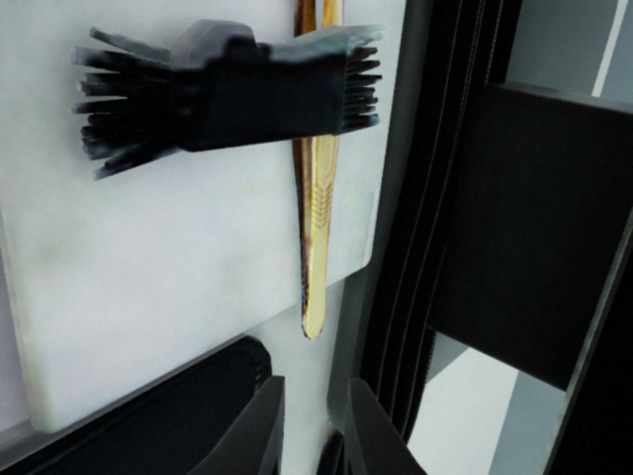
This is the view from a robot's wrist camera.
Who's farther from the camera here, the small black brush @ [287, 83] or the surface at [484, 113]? the surface at [484, 113]
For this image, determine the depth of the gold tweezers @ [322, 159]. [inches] 4.0 in
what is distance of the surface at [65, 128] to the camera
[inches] 2.7 in
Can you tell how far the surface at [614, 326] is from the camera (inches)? 2.8 in
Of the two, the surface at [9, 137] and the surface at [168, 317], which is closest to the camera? the surface at [9, 137]
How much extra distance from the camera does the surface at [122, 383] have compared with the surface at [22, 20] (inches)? 1.1 in
